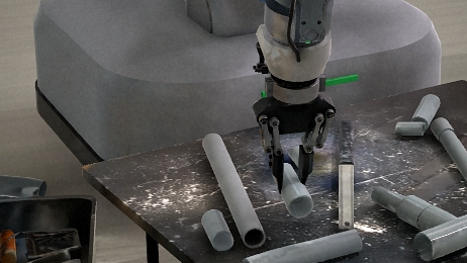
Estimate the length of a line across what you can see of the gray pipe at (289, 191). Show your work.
Actual size ≈ 2.8 cm
Edge pixels: (282, 196), (303, 185)
Size in the image = √((303 - 282)² + (196 - 185)²) = 24 px
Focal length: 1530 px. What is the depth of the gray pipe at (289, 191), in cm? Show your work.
Depth = focal length · actual size / size in the image = 1530 · 2.8 / 24 = 178.5 cm
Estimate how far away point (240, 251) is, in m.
1.766
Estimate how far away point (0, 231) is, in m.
2.084
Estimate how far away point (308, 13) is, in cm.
160.6
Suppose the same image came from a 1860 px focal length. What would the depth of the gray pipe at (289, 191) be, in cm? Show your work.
Depth = focal length · actual size / size in the image = 1860 · 2.8 / 24 = 217.0 cm
